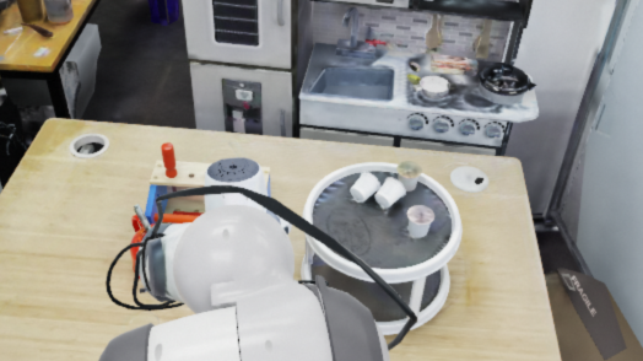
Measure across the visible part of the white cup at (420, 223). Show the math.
Actual span ≈ 5.9 cm
Edges: (420, 205), (420, 236)
Span in the image = 236 − 205 = 31 px
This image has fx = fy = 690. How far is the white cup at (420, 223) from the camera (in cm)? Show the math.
Depth = focal length × actual span / span in the image = 690 × 5.9 / 31 = 131.3 cm
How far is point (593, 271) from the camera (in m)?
2.344
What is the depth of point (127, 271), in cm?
142.4
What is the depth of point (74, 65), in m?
2.752
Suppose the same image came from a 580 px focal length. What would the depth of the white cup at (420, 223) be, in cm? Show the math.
Depth = focal length × actual span / span in the image = 580 × 5.9 / 31 = 110.4 cm
